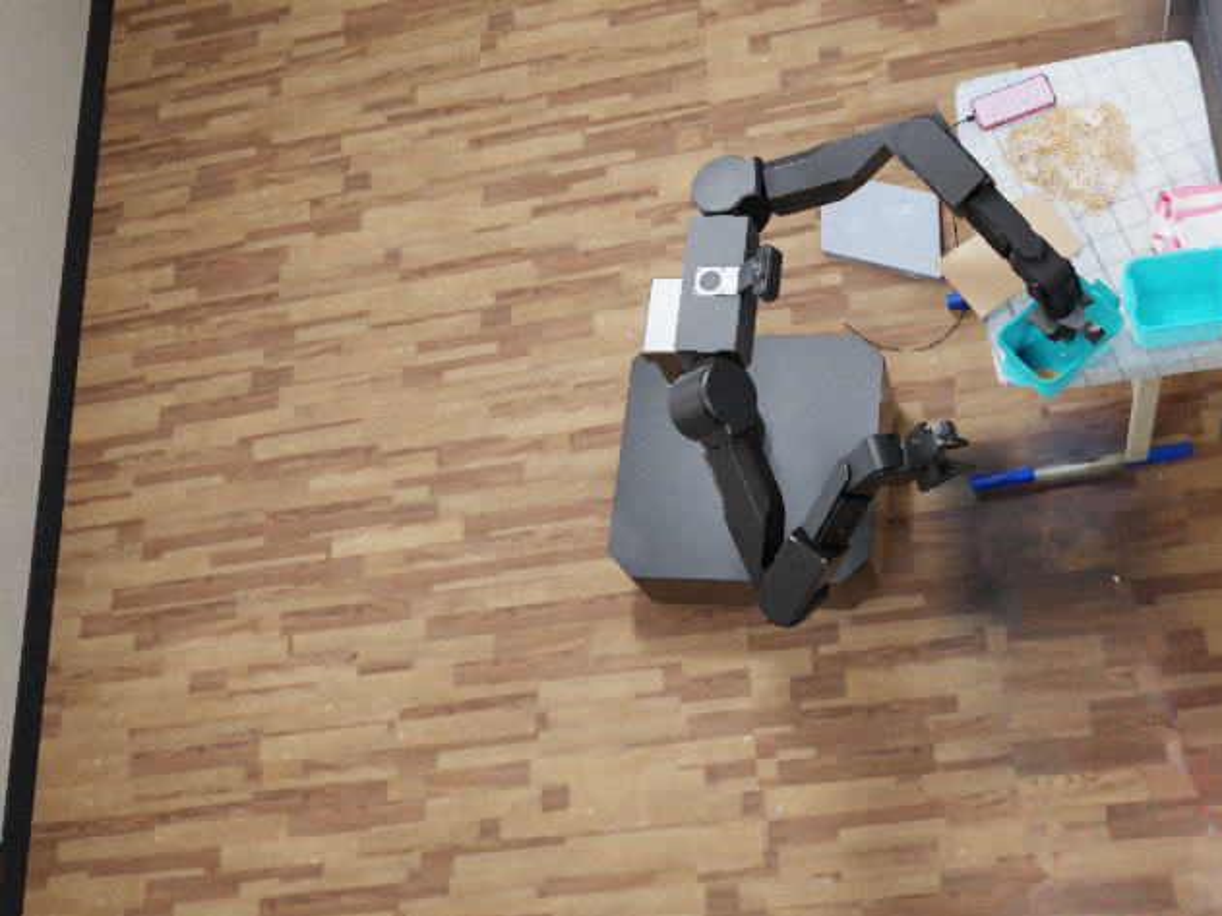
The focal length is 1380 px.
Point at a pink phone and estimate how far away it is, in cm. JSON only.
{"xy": [1023, 97], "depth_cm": 267.8}
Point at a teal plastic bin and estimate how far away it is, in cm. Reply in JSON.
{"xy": [1190, 285], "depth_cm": 249.3}
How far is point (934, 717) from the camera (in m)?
3.12
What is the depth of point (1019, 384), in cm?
242.6
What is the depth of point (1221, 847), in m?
2.91
